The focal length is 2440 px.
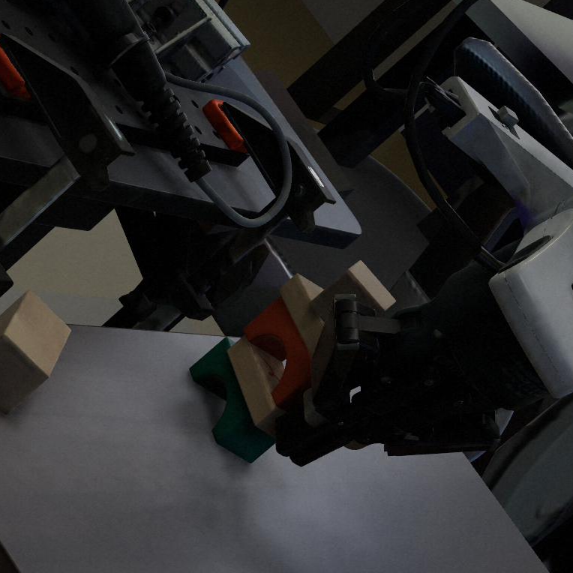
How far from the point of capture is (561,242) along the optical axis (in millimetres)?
1124

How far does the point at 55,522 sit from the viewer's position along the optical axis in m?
1.093

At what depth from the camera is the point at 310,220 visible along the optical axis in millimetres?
1531

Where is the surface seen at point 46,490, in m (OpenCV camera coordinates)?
(-0.109, 0.093, 1.108)

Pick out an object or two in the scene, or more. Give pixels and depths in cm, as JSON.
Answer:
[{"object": "natural arch block", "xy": [22, 340], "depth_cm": 112.2}]

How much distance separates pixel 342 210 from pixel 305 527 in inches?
16.68

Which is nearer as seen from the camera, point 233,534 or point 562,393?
point 562,393

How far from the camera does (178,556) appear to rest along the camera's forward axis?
117.0cm

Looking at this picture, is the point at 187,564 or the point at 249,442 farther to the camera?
the point at 249,442

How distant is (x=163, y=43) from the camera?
5.128 feet

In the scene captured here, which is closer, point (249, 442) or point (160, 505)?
point (160, 505)

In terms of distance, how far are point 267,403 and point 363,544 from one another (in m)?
0.136

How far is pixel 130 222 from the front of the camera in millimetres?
1581

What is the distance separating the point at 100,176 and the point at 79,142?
22 millimetres

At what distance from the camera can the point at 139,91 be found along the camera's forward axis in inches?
56.76

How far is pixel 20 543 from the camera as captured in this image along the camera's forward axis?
105.4cm

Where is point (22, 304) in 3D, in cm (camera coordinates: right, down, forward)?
(-12.4, 0.8, 114.9)

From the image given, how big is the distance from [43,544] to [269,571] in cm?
20.0
